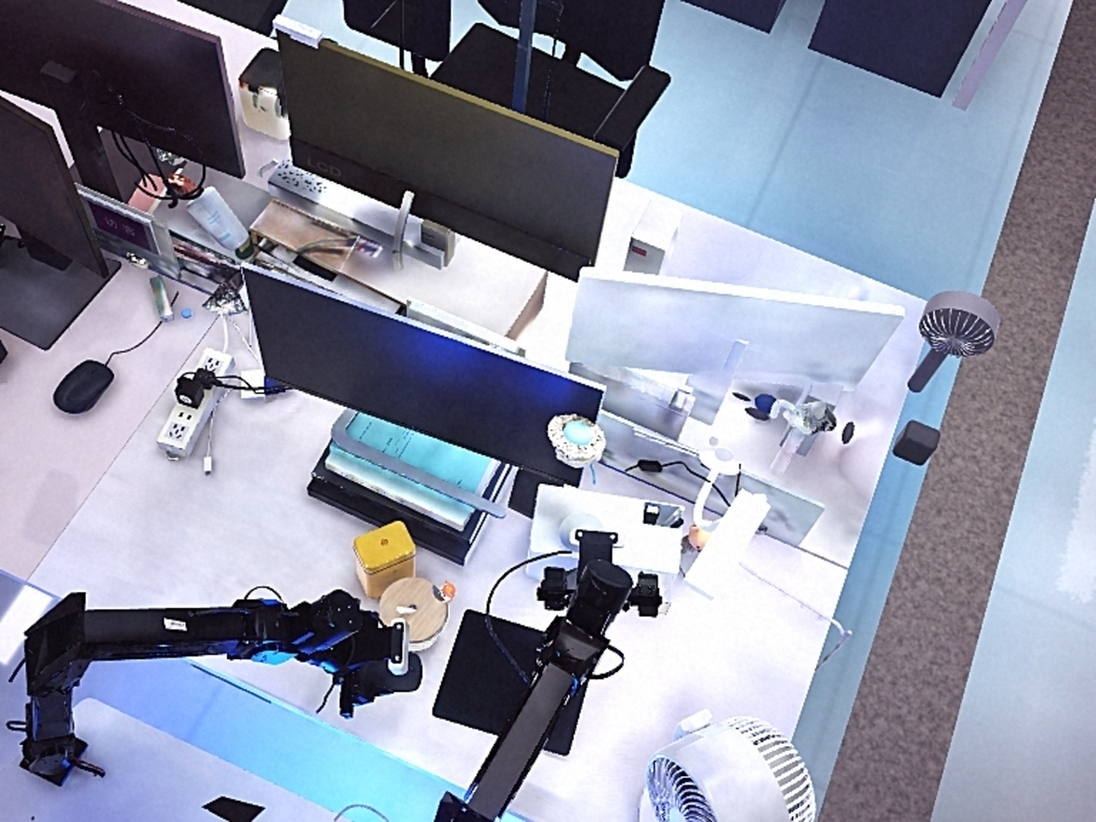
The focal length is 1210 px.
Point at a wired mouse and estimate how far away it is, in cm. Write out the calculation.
Position in the image: (97, 378)
Opposite edges: (64, 411), (100, 362)
Apparent size = sqrt((100 - 64)^2 + (411 - 362)^2) = 61 px
True size: about 10.5 cm
Depth = focal length * true size / apparent size = 1210 * 10.5 / 61 = 208.3 cm
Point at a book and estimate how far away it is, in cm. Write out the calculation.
Position in the image: (367, 478)
Opposite edges: (326, 458), (466, 522)
Apparent size = sqrt((466 - 326)^2 + (522 - 458)^2) = 154 px
True size: about 24.9 cm
Depth = focal length * true size / apparent size = 1210 * 24.9 / 154 = 195.6 cm
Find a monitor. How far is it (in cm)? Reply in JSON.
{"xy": [423, 376], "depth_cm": 171.8}
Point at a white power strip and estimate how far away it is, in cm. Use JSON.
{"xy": [183, 437], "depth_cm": 198.7}
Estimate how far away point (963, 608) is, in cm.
281.4
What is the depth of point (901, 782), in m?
2.61
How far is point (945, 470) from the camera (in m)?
2.99
